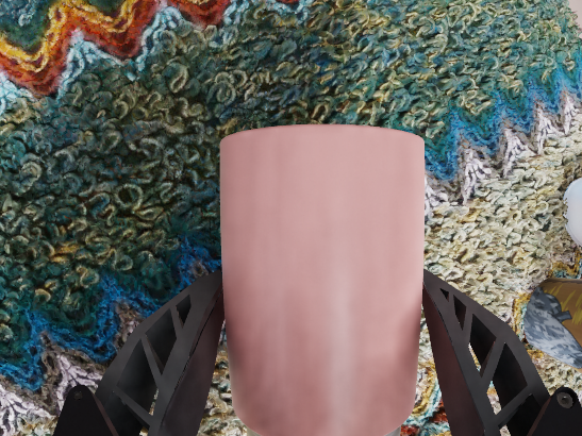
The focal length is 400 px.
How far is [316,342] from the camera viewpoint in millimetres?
99

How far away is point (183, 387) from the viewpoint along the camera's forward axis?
95mm

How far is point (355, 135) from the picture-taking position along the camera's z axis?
9.6 centimetres

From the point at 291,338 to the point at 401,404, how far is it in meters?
0.043

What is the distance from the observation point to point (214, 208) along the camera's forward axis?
178 mm

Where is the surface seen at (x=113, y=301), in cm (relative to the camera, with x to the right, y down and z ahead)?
(-8.2, 3.7, 16.7)

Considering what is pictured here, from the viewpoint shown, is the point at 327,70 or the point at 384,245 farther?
the point at 327,70

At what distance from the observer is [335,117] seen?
193mm

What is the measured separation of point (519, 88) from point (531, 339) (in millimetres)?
180

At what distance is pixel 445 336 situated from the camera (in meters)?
0.102

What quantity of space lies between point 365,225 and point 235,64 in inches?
4.61

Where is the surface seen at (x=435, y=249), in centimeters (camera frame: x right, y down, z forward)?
(8.2, 1.8, 21.3)

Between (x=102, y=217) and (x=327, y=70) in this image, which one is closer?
(x=102, y=217)

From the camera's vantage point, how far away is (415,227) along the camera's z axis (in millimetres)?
108

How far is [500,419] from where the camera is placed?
0.077m

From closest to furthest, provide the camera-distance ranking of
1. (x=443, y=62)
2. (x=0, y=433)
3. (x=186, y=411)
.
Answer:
(x=186, y=411) → (x=0, y=433) → (x=443, y=62)

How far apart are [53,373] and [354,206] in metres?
0.165
